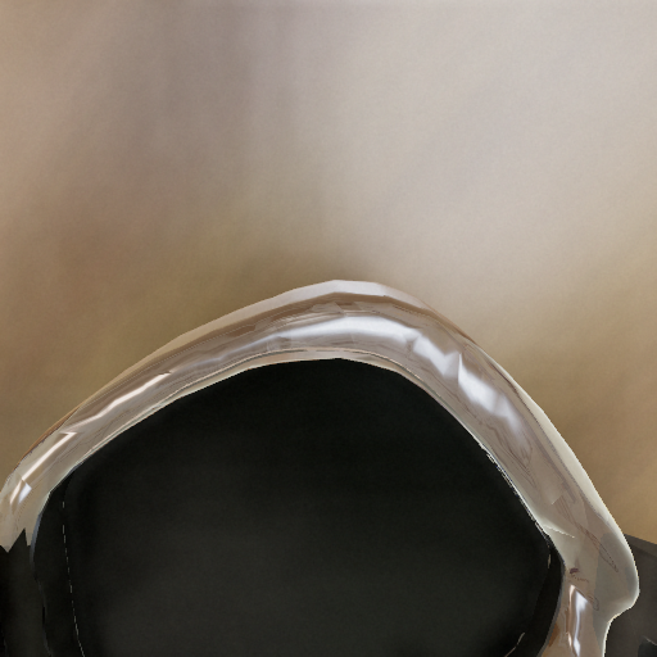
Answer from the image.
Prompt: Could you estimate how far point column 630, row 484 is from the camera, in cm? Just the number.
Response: 13.4

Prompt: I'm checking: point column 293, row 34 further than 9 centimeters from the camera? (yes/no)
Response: Yes.

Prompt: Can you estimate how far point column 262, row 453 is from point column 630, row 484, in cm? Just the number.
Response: 7.4

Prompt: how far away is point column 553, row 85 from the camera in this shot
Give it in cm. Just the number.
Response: 11.5

